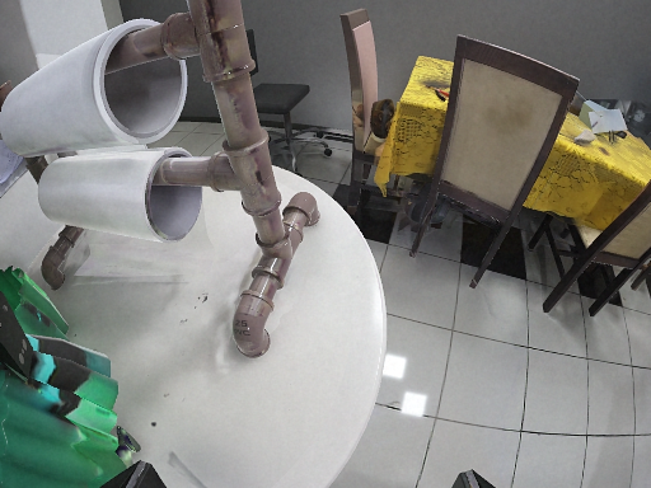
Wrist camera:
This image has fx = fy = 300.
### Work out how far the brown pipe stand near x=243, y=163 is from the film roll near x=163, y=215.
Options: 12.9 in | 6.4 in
6.4 in

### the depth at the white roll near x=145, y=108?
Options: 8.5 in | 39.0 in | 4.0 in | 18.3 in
8.5 in

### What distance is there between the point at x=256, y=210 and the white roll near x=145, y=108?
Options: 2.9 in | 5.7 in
5.7 in

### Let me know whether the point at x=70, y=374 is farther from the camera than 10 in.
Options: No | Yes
No

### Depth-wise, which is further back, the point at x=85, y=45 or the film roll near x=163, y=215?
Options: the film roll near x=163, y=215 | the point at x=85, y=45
the film roll near x=163, y=215

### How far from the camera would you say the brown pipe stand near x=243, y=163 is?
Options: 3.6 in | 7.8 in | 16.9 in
7.8 in

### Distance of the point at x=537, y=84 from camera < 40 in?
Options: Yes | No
Yes

